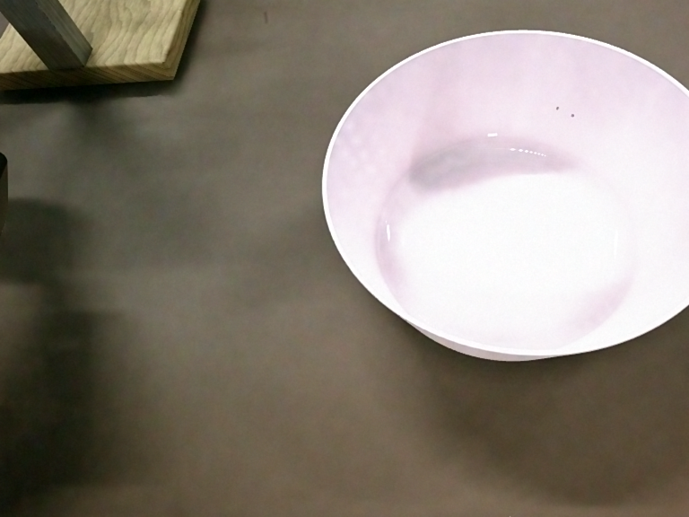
The nearer to the camera, of the spot at pixel x=520, y=318 and the bowl seen at x=462, y=167, is the spot at pixel x=520, y=318.
In camera coordinates, the spot at pixel x=446, y=9 has a depth of 26.9cm.
From where the picture was taken, the spot at pixel x=175, y=390 is about 19.4cm away.
The camera sees the spot at pixel x=292, y=166 at a depth of 23.6cm.
